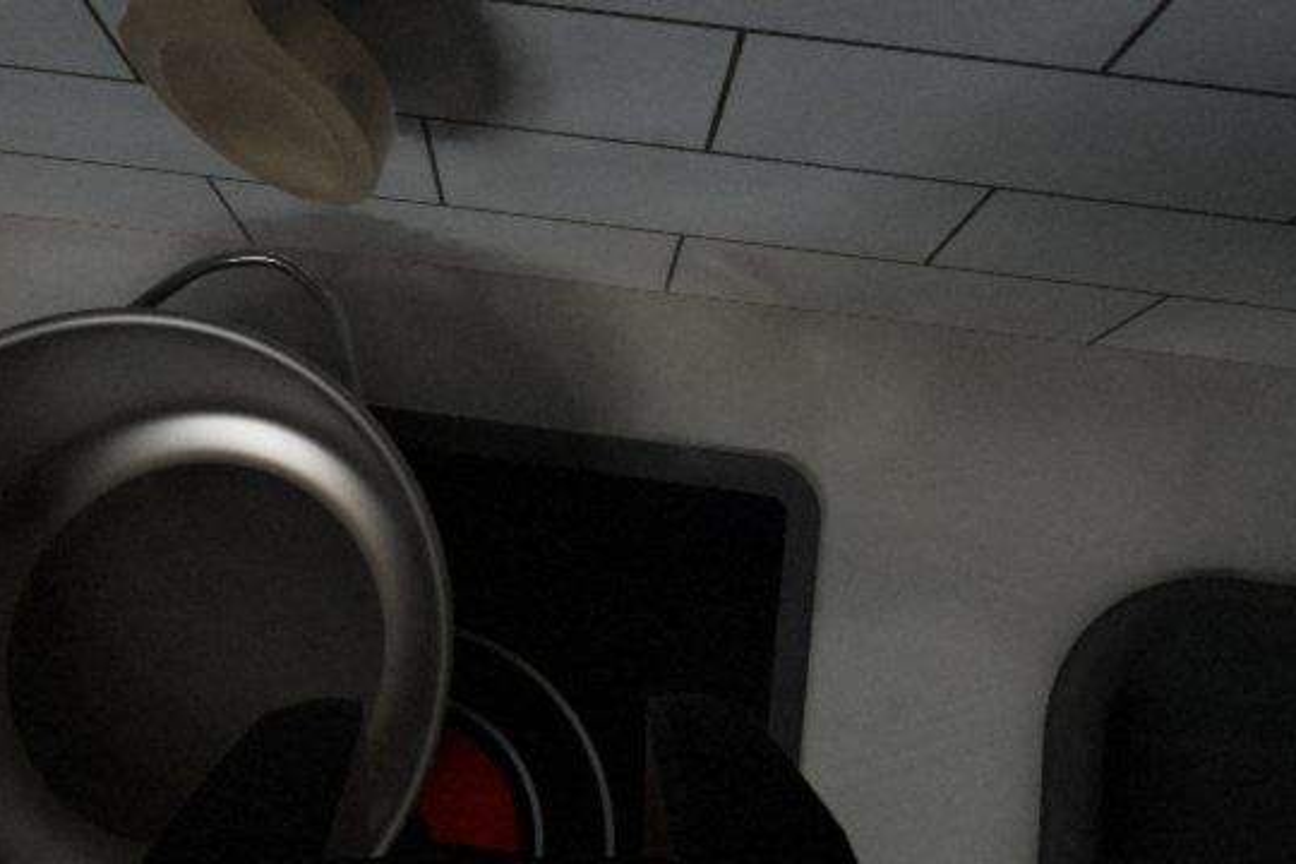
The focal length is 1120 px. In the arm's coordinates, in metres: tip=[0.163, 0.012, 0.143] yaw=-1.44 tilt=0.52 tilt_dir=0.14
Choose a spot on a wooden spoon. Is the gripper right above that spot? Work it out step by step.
Wooden spoon: pixel (286, 109)
Spot straight below the gripper: (530, 721)
Gap right in the image ≈ -0.030 m
Gap up in the image ≈ 0.086 m
Image right, in the arm's axes = (cos(yaw), sin(yaw)) = (cos(-1.44), sin(-1.44)) = (0.130, -0.991)
Image up, in the arm's axes = (-sin(yaw), cos(yaw)) = (0.991, 0.130)
Move = gap right * image right + gap up * image up = -0.030 * (0.130, -0.991) + 0.086 * (0.991, 0.130) = (0.081, 0.041) m
New position = tip + move = (0.163, 0.012) + (0.081, 0.041) = (0.244, 0.053) m
Length of the move = sqrt(0.081^2 + 0.041^2) = 0.091 m
Lined up (within 0.02 m)? 0.091 >= 0.02, so no
